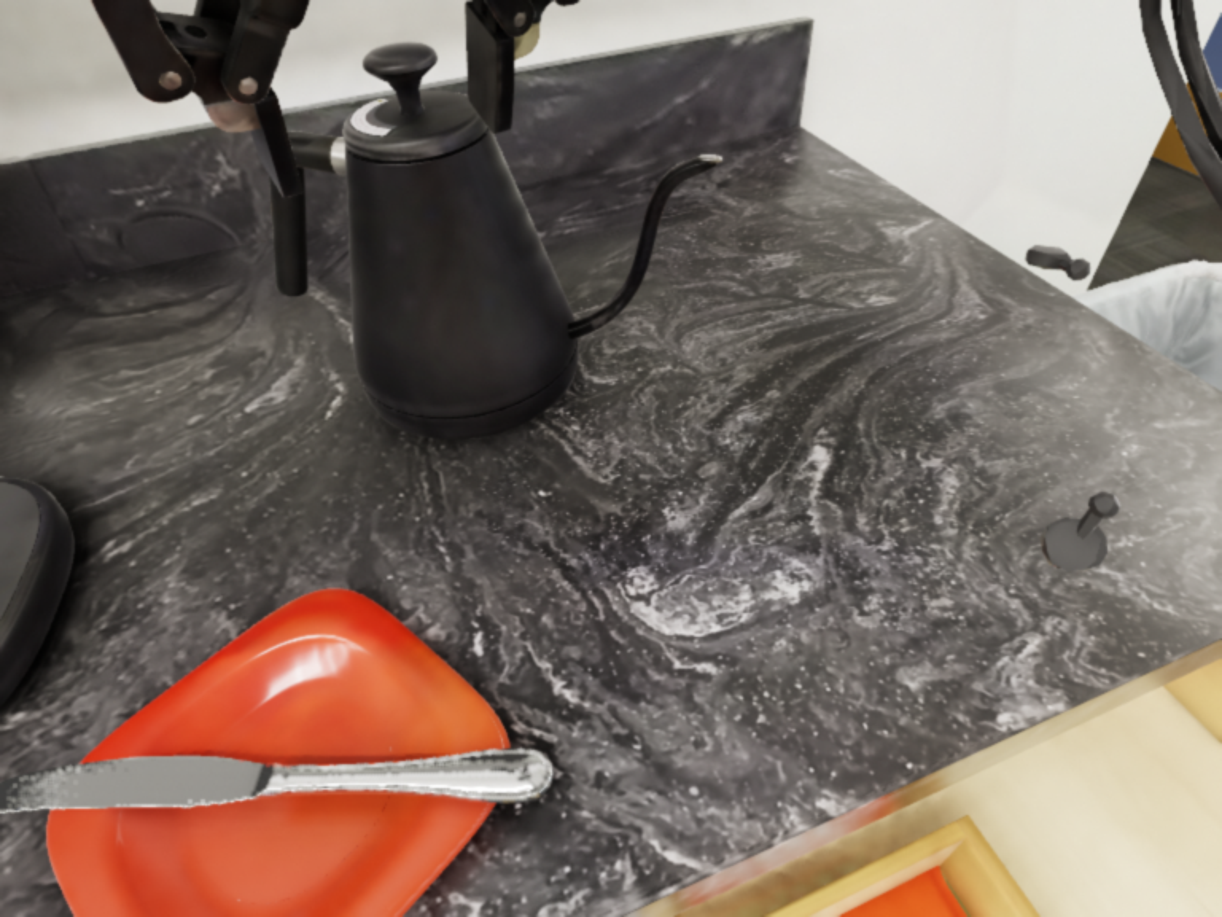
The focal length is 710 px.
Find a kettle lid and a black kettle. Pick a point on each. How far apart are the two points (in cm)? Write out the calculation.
Kettle lid: pixel (428, 117), depth ≈ 36.2 cm
Black kettle: pixel (427, 316), depth ≈ 38.9 cm
Difference across the image ≈ 9.6 cm
Depth difference = 38.9 - 36.2 = 2.7 cm
Straight-line distance = √(difference across the image² + depth difference²) = √(9.6² + 2.7²) = 10.0 cm
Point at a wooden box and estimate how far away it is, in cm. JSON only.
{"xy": [960, 871], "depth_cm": 36.8}
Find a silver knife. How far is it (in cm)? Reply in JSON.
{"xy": [223, 787], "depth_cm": 28.1}
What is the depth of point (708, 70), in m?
0.684
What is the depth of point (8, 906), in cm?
27.1
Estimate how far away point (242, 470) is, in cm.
43.3
